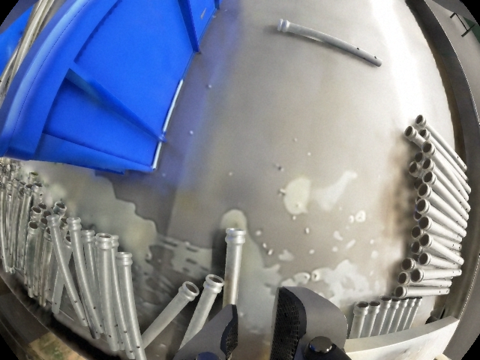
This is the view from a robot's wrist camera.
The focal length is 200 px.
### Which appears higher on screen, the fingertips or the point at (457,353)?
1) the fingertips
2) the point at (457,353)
1) the fingertips

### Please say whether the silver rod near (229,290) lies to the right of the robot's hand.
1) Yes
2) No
2) No

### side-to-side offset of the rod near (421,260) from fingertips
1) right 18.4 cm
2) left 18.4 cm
1) right 18.4 cm

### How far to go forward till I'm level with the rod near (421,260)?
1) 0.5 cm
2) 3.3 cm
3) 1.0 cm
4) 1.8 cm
2) 3.3 cm

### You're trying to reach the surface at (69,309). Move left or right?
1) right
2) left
2) left

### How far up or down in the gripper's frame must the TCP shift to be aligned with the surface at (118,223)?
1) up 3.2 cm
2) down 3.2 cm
1) up 3.2 cm

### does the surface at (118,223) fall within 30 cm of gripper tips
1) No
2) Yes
2) Yes

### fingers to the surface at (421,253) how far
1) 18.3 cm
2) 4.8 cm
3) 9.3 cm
1) 18.3 cm

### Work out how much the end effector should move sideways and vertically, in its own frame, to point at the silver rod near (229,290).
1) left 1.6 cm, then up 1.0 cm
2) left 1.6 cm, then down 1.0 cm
2) left 1.6 cm, then down 1.0 cm

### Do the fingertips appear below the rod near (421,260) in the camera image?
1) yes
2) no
1) yes

